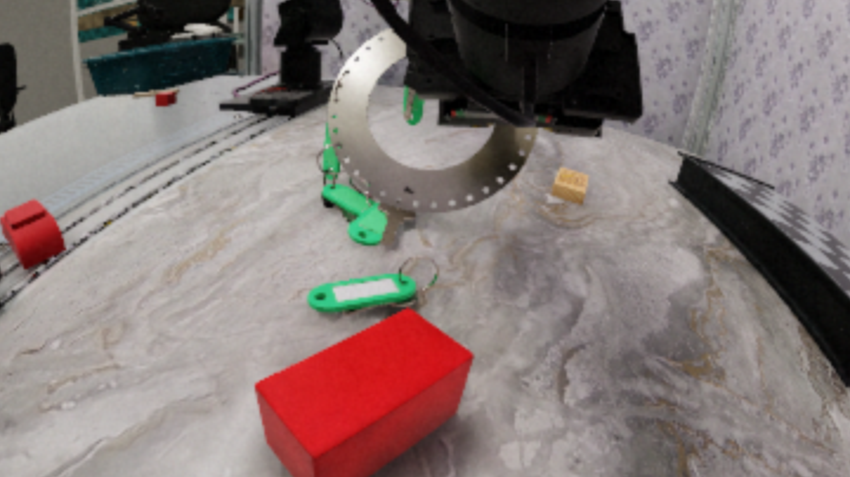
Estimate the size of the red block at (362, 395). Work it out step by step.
Actual size ~ 6.4 cm
Edge pixels: (276, 453), (450, 337)
Size in the image = sqrt((450 - 276)**2 + (453 - 337)**2) = 209 px
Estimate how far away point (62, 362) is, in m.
0.14
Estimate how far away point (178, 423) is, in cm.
12.9
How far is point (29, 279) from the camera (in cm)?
19.2
